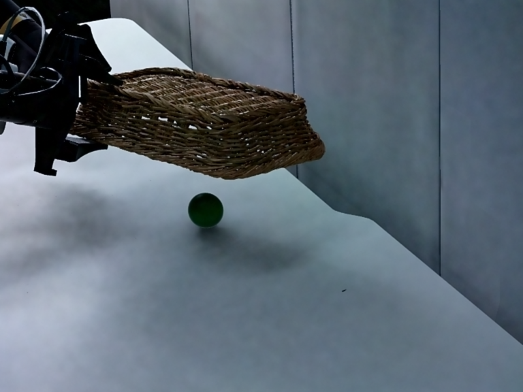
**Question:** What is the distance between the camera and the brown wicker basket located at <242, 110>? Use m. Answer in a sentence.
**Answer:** The brown wicker basket located at <242, 110> appears at a camera distance of 1.99 m.

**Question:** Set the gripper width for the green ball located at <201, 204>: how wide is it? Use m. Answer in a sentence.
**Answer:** The true width of the green ball located at <201, 204> is 0.04 m.

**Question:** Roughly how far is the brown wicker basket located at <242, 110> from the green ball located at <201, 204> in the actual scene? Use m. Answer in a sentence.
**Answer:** The real-world distance between the brown wicker basket located at <242, 110> and the green ball located at <201, 204> is approximately 0.17 m.

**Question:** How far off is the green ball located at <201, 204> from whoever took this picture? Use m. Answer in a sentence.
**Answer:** The range from the camera to the green ball located at <201, 204> is 2.11 m.

